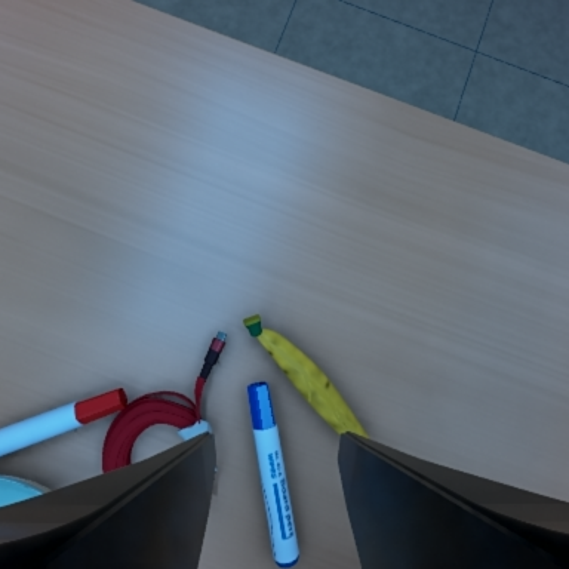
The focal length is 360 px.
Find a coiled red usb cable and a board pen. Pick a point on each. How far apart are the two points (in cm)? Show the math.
Coiled red usb cable: at (125, 433), depth ≈ 25.8 cm
Board pen: at (282, 541), depth ≈ 24.8 cm
Gap across the image ≈ 13.4 cm
Depth gap = 25.8 - 24.8 = 1.0 cm
Distance = √(gap across the image² + depth gap²) = √(13.4² + 1.0²) = 13.4 cm
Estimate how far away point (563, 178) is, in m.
0.31
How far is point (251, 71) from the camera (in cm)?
30.6
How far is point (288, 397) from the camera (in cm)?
27.8
